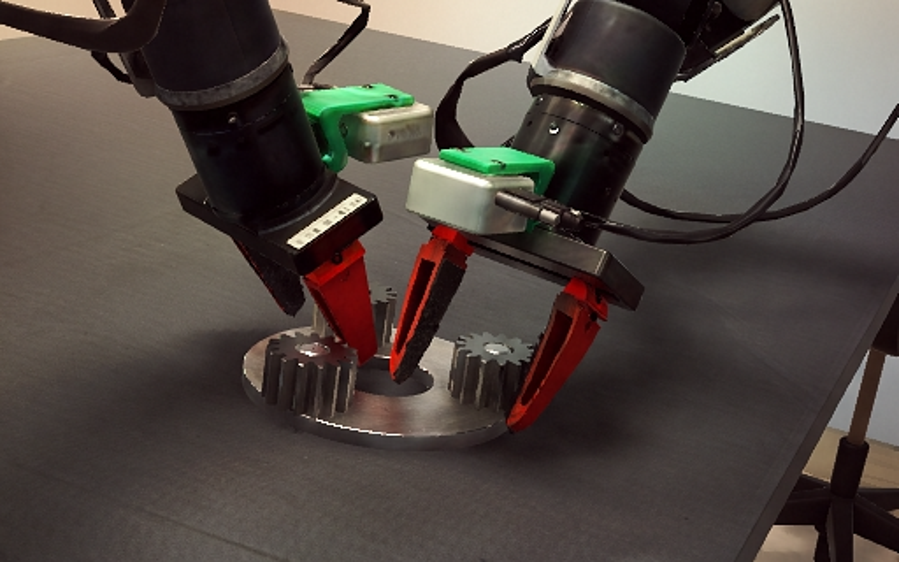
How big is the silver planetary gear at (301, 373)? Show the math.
Physical span ≈ 4.3 cm
Endpoints: (263, 370), (356, 379)
Span in the image = √((356 - 263)² + (379 - 370)²) = 93 px
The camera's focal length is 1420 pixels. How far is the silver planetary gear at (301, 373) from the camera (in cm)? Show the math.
Distance from the camera = focal length · physical span / span in the image = 1420 · 4.3 / 93 = 65.7 cm
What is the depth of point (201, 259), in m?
0.858
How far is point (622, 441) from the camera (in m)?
0.686
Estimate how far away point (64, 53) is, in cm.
139.4
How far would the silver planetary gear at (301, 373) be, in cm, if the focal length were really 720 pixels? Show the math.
Distance from the camera = focal length · physical span / span in the image = 720 · 4.3 / 93 = 33.3 cm
